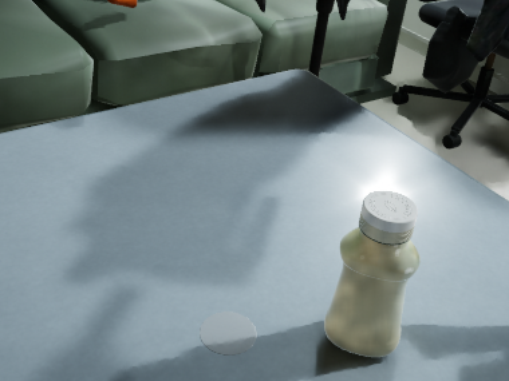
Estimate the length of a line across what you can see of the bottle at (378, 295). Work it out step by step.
True size ≈ 5.3 cm
Endpoints: (336, 285), (404, 301)
Size in pixels = √((404 - 336)² + (301 - 285)²) = 70 px
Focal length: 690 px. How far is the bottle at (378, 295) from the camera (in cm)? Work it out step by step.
Distance = focal length × true size / size in pixels = 690 × 5.3 / 70 = 52.2 cm
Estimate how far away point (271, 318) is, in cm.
57.7
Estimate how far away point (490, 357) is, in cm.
56.3
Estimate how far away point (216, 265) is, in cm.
62.8
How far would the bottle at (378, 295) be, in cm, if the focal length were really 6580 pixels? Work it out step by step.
Distance = focal length × true size / size in pixels = 6580 × 5.3 / 70 = 498.2 cm
